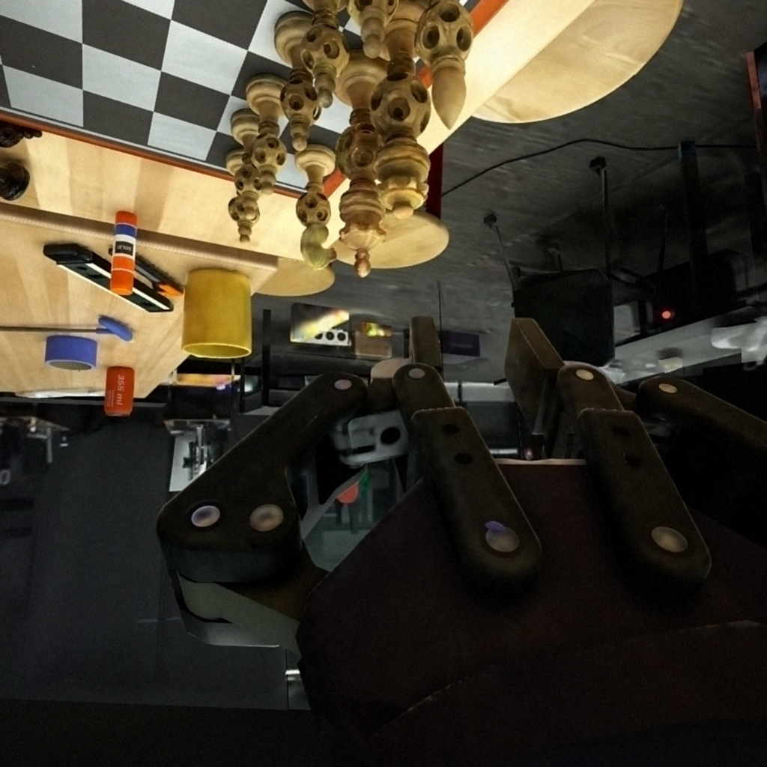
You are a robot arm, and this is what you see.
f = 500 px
<question>How far does the hand have to reach forward to get level with the pale pawn at (324, 32)? Measure in cm. Return JSON.</question>
<answer>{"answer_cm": 11.1}</answer>
<question>how far left-right is the pale pawn at (324, 32) relative to the hand
Measure in cm. Return JSON. Use signs: + is right.</question>
<answer>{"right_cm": -5.4}</answer>
<question>Which way and how far, on each of its three axes, should the hand travel to reach point (302, 52)? Measure in cm. Return JSON. Use signs: + is right and down and forward.</question>
<answer>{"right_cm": -6.4, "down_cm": -8.8, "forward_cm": 11.5}</answer>
<question>Point (252, 64), left of the hand or right of it? Return JSON.</question>
<answer>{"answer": "left"}</answer>
